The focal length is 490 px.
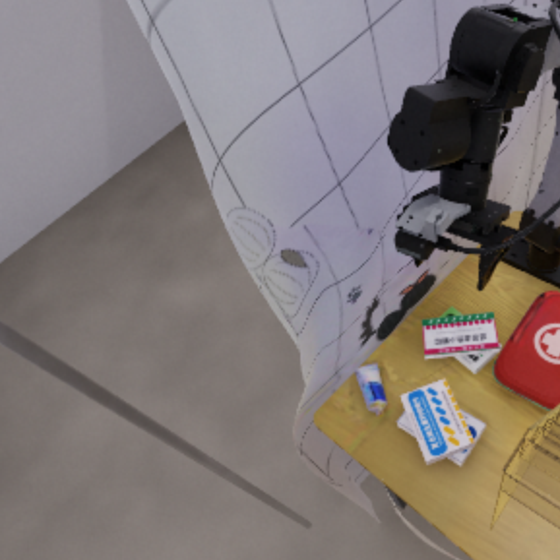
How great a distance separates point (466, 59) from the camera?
1.513ft

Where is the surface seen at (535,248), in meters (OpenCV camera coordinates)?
(0.474, -0.059, 0.813)

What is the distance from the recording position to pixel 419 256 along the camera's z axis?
508mm

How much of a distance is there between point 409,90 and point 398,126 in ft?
0.114

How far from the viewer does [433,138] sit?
0.438 meters

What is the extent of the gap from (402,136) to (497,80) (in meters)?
0.098

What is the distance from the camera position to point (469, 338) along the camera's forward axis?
0.797m

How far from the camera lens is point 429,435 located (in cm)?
71.6

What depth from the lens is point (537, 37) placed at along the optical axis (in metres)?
0.430

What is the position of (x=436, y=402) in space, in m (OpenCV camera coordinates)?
(0.265, 0.198, 0.743)

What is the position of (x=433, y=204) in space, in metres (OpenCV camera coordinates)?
(0.176, -0.082, 0.520)

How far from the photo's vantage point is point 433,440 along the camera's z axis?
709 millimetres

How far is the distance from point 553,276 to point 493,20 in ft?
1.814

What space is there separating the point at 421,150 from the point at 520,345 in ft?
1.495

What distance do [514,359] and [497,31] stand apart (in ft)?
1.640

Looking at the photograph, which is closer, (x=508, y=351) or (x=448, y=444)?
(x=448, y=444)

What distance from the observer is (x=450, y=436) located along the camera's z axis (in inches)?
27.64

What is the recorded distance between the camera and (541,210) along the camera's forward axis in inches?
28.87

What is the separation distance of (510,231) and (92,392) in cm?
55.2
